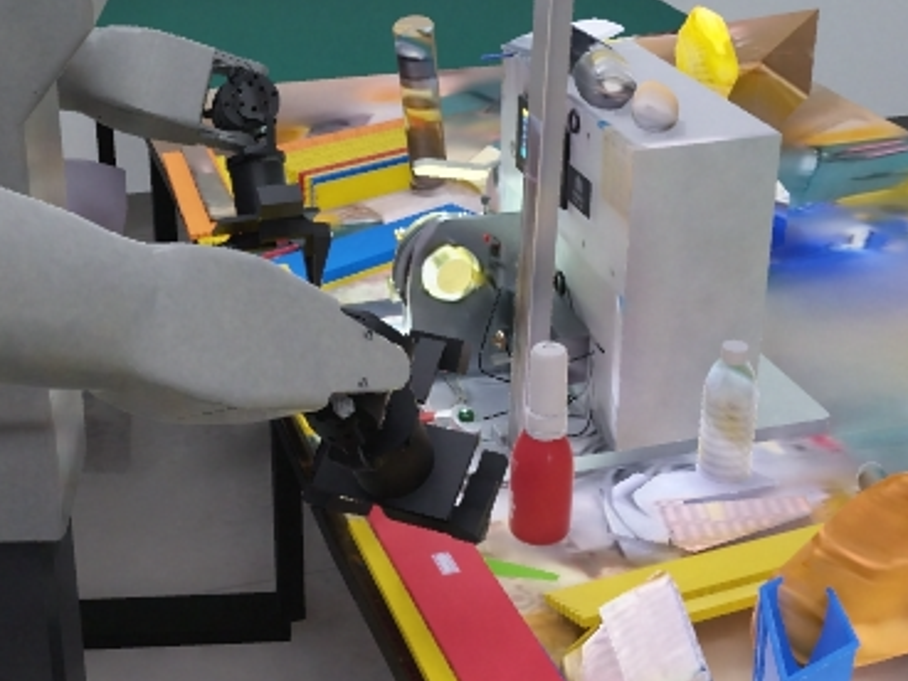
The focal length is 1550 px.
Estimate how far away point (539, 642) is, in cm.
124.4
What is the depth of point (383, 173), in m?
2.240
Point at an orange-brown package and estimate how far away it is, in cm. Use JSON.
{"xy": [904, 598], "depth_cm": 117.9}
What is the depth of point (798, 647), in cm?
121.3
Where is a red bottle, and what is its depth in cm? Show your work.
Position in the image: (536, 502)
Opposite edges: (508, 486), (571, 489)
Size in pixels = √((571 − 508)² + (489 − 486)²) = 63 px
Actual size ≈ 5.8 cm
Distance = focal length × actual size / size in pixels = 1550 × 5.8 / 63 = 142.7 cm
